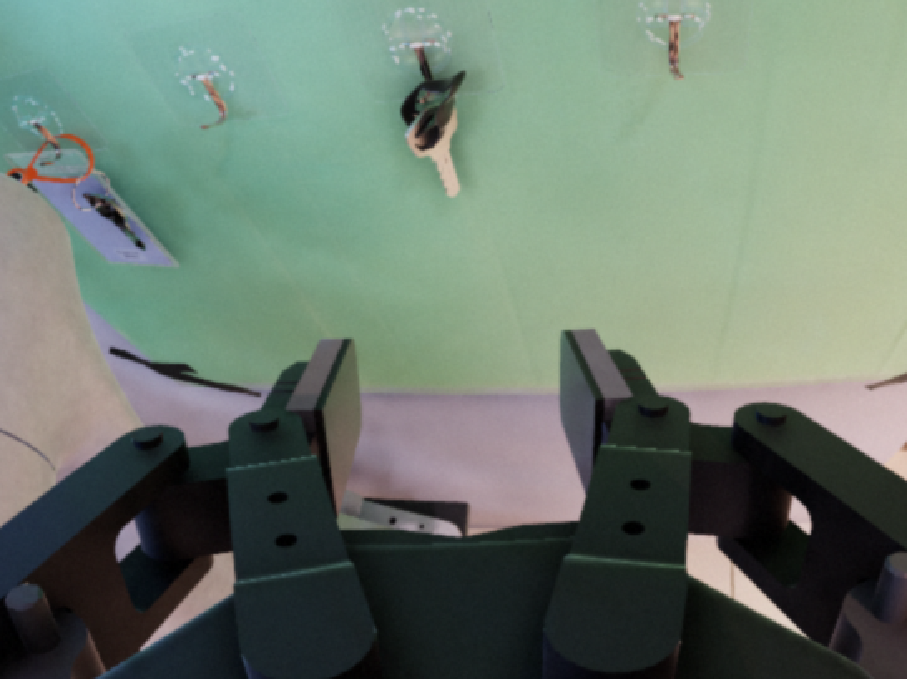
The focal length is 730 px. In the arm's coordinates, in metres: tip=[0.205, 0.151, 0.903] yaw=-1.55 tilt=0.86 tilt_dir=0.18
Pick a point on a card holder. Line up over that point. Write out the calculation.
Card holder: at (78, 196)
Where the gripper would land: (599, 643)
Offset right in the picture ~ -0.228 m
Offset up in the picture ~ 0.176 m
Picture right, in the arm's axes = (cos(yaw), sin(yaw)) = (cos(-1.55), sin(-1.55)) = (0.021, -1.000)
Picture up, in the arm's axes = (-sin(yaw), cos(yaw)) = (1.000, 0.021)
Move = offset right * picture right + offset up * picture up = -0.228 * (0.021, -1.000) + 0.176 * (1.000, 0.021) = (0.171, 0.232) m
Target = tip + move = (0.205, 0.151) + (0.171, 0.232) = (0.376, 0.383) m
Distance to move = sqrt(0.171**2 + 0.232**2) = 0.288 m
Already lined up (within 0.02 m)? 0.288 >= 0.02, so no
